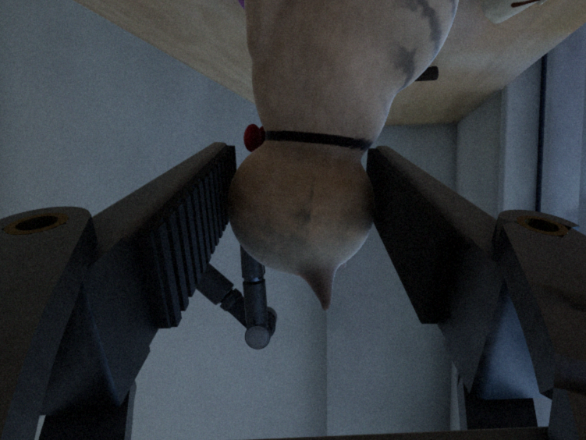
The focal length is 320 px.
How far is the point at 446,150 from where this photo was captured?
73.4cm

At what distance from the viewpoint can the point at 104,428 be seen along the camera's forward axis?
0.047 meters

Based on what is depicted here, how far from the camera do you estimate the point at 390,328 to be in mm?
833

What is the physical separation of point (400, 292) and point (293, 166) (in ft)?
2.670

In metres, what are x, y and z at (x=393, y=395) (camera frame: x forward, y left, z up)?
(0.854, -0.277, -0.464)

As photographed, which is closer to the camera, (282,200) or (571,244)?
(571,244)

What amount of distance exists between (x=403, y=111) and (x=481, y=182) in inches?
7.81

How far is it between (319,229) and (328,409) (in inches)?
39.02

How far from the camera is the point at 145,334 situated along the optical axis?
0.184 ft

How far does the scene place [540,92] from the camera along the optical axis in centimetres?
41.6

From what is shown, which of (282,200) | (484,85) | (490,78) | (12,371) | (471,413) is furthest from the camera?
(484,85)

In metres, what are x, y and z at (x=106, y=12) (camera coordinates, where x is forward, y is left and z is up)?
(0.260, 0.146, 0.167)

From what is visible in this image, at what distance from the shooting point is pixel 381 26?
65 millimetres

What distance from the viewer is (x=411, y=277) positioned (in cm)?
6.4

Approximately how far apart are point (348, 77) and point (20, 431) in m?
0.071

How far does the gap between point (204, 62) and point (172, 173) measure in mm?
341

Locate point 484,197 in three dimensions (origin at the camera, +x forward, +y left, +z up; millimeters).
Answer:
(524, -339, 41)

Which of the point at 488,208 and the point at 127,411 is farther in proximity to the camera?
the point at 488,208

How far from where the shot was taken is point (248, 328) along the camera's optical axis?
0.715 m

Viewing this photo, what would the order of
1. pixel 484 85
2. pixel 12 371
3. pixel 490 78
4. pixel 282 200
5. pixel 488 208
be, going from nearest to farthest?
1. pixel 12 371
2. pixel 282 200
3. pixel 490 78
4. pixel 484 85
5. pixel 488 208

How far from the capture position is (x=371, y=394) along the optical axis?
0.872 meters

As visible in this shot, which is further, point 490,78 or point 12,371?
point 490,78
